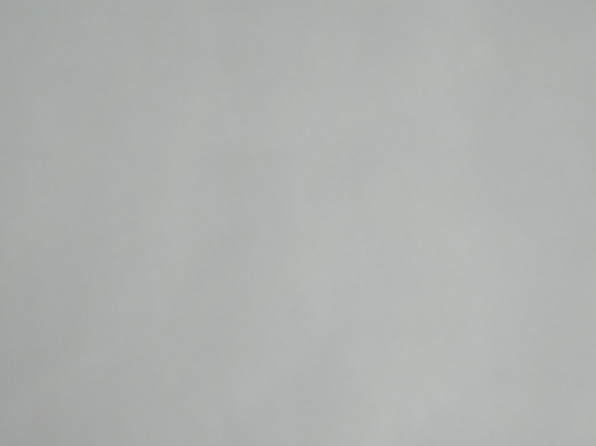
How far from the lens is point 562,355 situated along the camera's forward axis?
9.38 inches

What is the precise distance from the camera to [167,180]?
25.1 cm

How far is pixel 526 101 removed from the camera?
25.5 centimetres

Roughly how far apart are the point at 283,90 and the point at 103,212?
0.029m

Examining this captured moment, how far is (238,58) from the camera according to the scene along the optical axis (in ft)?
0.850

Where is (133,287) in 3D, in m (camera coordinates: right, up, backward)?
(-0.020, -0.008, -0.245)

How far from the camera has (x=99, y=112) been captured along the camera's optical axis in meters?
0.256

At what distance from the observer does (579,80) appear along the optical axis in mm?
256

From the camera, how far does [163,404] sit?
23.7 cm

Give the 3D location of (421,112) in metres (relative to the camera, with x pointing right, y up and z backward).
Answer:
(0.016, 0.014, -0.254)

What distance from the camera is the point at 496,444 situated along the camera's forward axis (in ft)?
0.766

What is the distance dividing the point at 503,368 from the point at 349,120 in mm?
40

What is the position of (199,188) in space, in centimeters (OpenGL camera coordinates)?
(-1.2, 0.4, -25.0)

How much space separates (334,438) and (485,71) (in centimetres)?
5.5

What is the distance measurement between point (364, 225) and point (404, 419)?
2.7 cm

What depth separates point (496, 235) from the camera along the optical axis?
24.6 centimetres
